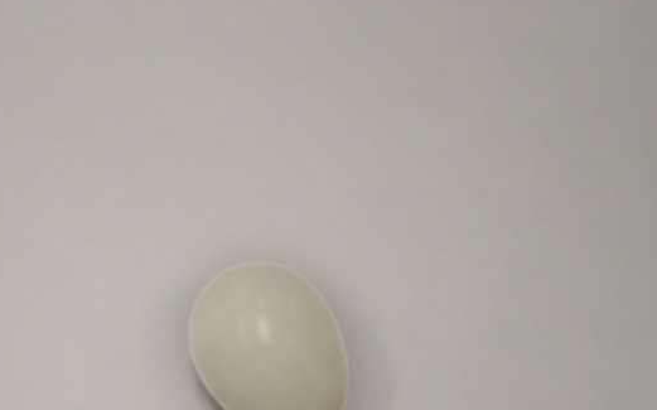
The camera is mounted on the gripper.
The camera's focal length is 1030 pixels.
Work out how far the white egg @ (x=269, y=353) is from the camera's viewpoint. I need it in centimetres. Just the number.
31
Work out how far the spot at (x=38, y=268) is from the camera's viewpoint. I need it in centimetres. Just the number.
36
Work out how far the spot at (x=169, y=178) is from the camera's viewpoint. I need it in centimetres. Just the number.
38
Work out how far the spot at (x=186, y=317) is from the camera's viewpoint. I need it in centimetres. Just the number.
36
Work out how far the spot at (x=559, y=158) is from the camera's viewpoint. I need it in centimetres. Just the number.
41
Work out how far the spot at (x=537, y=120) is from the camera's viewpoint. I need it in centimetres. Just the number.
41
